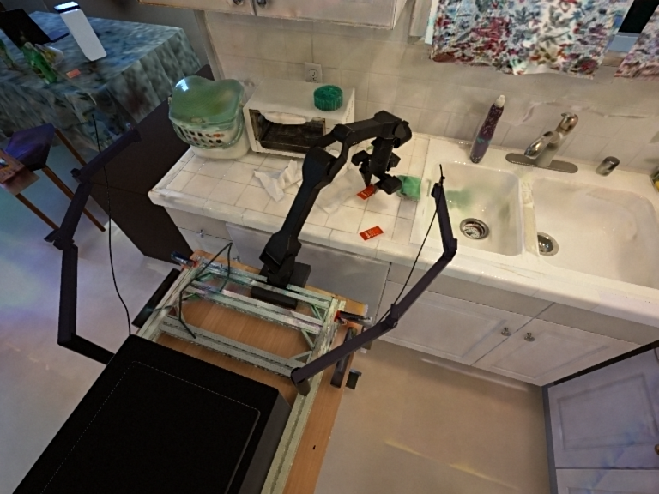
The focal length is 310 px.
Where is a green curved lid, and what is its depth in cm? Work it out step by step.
Pixel: (199, 117)
Opposite edges: (172, 122), (243, 113)
Size in pixels = √((243 − 172)² + (122 − 113)²) = 72 px
Real size ≈ 24.9 cm
Depth = focal length × real size / size in pixels = 310 × 24.9 / 72 = 107.2 cm
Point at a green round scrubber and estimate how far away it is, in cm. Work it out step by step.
Pixel: (331, 99)
Opposite edges: (314, 98), (343, 98)
Size in pixels = 343 − 314 = 29 px
Real size ≈ 9.8 cm
Depth = focal length × real size / size in pixels = 310 × 9.8 / 29 = 104.8 cm
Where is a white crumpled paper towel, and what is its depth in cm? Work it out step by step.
Pixel: (287, 175)
Opposite edges: (264, 186), (296, 161)
Size in pixels = √((296 − 264)² + (186 − 161)²) = 41 px
Real size ≈ 15.2 cm
Depth = focal length × real size / size in pixels = 310 × 15.2 / 41 = 114.9 cm
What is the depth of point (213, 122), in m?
1.059
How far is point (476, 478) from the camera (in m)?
1.358
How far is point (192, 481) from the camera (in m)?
0.488
